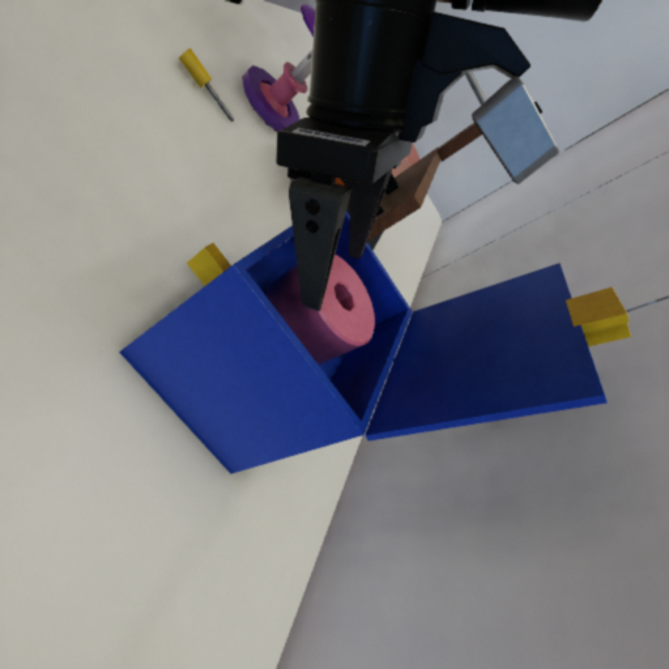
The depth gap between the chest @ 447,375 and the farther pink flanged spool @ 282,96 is 31.3 cm.
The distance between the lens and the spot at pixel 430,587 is 27.3 cm.
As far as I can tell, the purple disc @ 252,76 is 55.0 cm from the camera.
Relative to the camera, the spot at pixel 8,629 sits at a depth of 18.8 cm.
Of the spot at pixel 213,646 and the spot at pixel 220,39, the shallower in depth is the spot at pixel 213,646.
